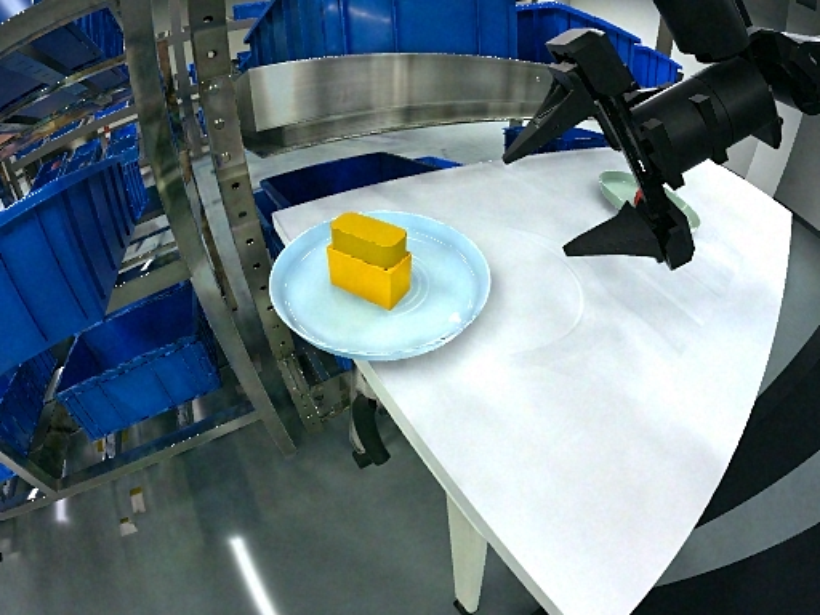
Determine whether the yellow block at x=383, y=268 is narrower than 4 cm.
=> no
